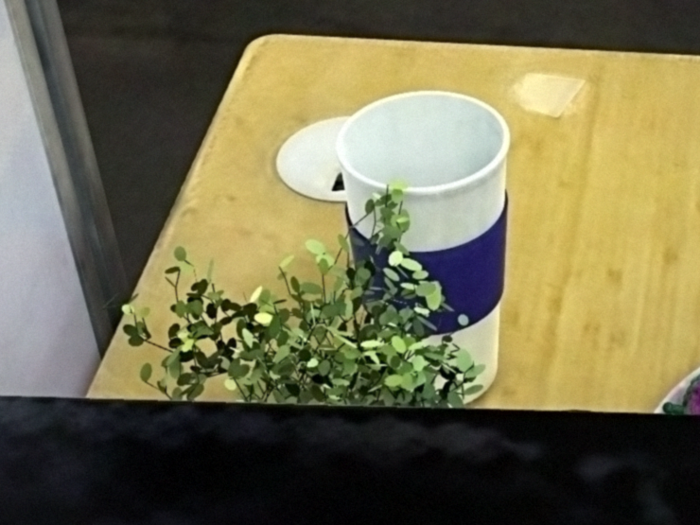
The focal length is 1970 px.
The estimated depth of the green plant at <322, 369> from the camera is 83 centimetres.
Point <642, 456> sits 64 centimetres from the camera.
Behind point <155, 508>, at a greater camera distance, sits point <427, 166>, by 43 centimetres.
The estimated depth of point <435, 250> from the camera is 100 centimetres.
Point <420, 480> has a depth from the camera of 64 centimetres.
